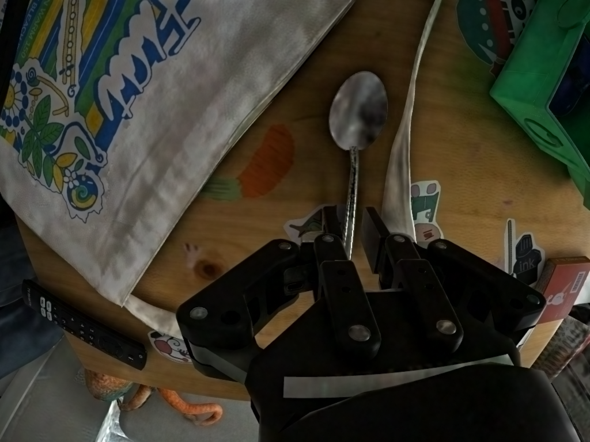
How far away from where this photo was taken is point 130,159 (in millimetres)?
169

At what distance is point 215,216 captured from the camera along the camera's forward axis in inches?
7.56

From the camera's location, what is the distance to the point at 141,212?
18.2cm

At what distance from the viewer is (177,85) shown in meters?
0.15

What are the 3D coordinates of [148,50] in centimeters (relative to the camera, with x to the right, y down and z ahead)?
(-8.5, -9.9, 14.0)

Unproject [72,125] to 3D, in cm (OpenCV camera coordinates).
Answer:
(-15.0, -6.4, 15.7)

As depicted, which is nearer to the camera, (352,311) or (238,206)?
(352,311)

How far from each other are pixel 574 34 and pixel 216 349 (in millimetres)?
209

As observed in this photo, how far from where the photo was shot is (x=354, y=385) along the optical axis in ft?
0.21

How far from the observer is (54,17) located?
0.12 metres

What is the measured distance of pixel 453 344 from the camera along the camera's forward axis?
68 mm

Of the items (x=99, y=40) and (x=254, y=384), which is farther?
(x=99, y=40)

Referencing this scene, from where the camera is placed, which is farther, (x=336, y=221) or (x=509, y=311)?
(x=336, y=221)

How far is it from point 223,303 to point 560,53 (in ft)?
0.62

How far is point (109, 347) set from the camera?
0.783 ft

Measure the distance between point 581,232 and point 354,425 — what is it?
31.0 cm

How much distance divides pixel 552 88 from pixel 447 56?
0.07 metres
